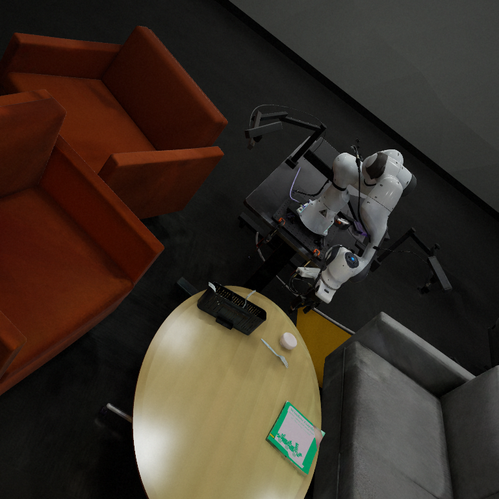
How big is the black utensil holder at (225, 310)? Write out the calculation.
Real size ≈ 26.1 cm
Opposite edges: (203, 294), (258, 326)
Apparent size = √((258 - 203)² + (326 - 294)²) = 64 px
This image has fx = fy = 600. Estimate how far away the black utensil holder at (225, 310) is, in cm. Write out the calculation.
Distance = focal length · real size / apparent size = 600 · 26.1 / 64 = 244.7 cm
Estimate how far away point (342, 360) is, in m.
3.14
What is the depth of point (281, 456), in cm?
212.8
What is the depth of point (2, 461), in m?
2.08
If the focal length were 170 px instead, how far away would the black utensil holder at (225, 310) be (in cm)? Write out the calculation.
Distance = focal length · real size / apparent size = 170 · 26.1 / 64 = 69.3 cm
